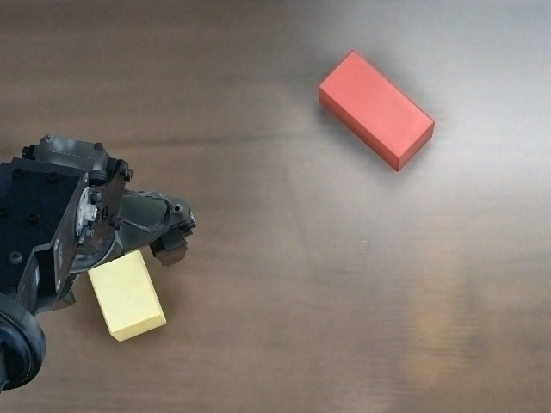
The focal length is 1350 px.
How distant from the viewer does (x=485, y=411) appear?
2.343 ft

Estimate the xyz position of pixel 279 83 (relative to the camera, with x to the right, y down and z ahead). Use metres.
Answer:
(0.002, -0.069, 0.761)

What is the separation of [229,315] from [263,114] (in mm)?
115

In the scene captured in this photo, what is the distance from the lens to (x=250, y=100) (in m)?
0.759

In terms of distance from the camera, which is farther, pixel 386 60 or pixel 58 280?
pixel 386 60

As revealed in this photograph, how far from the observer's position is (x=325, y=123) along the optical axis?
0.754 metres

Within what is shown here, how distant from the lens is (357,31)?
2.511 ft

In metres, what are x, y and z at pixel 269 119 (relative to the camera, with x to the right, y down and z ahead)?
(-0.003, -0.049, 0.756)

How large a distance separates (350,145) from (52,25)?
186 mm

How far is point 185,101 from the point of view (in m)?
0.761

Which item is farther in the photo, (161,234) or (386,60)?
(386,60)

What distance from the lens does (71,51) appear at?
30.38 inches

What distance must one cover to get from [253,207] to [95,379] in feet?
0.417

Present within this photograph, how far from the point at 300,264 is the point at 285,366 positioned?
0.185ft

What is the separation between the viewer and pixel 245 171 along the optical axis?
750mm

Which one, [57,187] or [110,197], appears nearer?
[57,187]

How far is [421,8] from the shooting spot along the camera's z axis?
0.766 meters
